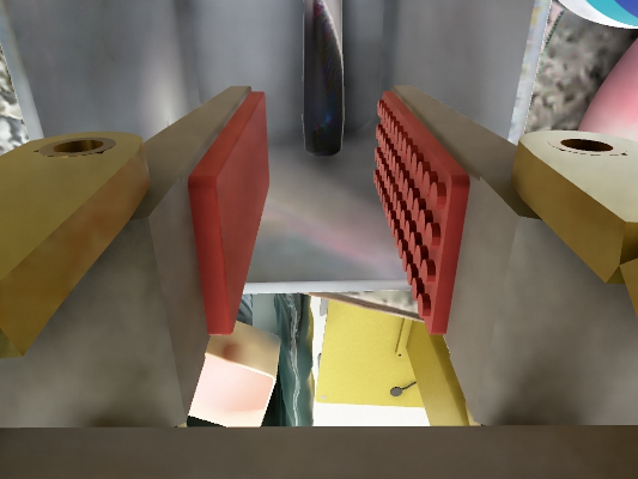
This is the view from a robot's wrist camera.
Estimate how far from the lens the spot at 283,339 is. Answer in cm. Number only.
69.4
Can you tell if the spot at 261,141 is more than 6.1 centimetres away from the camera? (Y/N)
Y
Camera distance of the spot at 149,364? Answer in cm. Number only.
4.3
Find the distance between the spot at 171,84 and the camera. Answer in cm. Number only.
18.0
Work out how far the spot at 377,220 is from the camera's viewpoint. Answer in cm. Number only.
15.1
